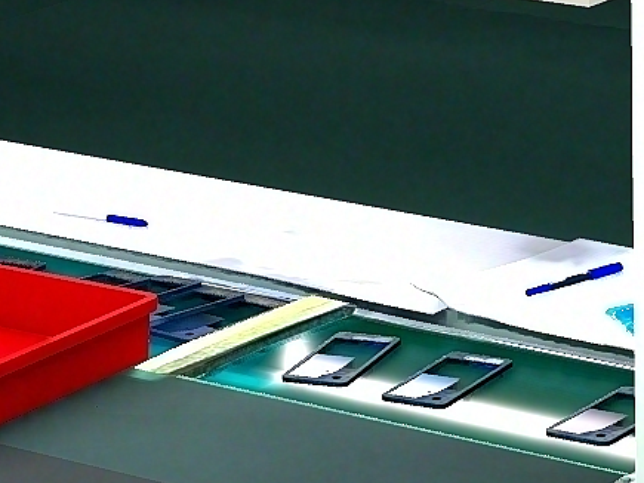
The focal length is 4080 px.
the surface at (313, 245) / the surface at (126, 202) distance - 0.31 m.
depth to the surface at (12, 482) - 4.04 m.
the surface at (126, 202) rearward offset from the surface at (576, 431) - 0.82 m.
the surface at (101, 280) depth estimate - 4.74 m.
camera range to the surface at (120, 431) - 4.18 m.
